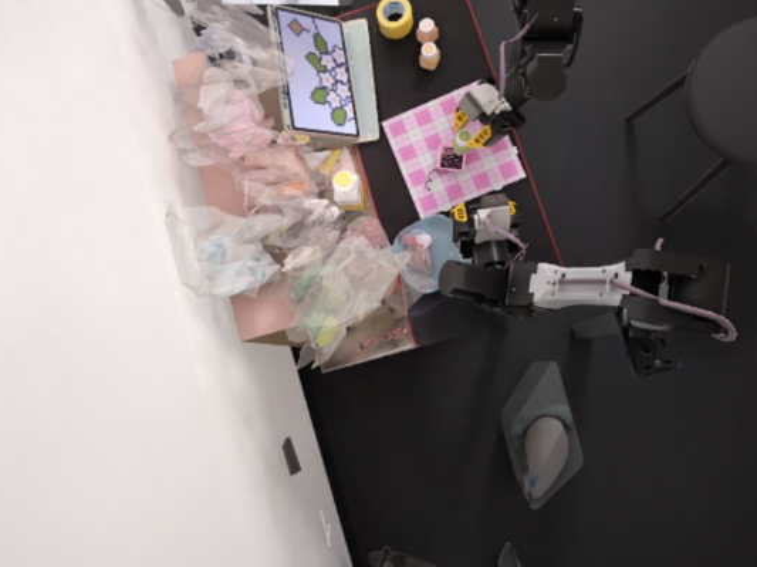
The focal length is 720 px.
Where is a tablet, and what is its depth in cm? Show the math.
Location: (327, 100)
Edges: (316, 14), (331, 144)
Apparent size = √((331 - 316)² + (144 - 14)²) = 131 px
Real size ≈ 25.4 cm
Distance = focal length × real size / apparent size = 720 × 25.4 / 131 = 139.6 cm
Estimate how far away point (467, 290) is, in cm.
114.1
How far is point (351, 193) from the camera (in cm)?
131.2
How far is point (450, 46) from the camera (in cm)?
141.8
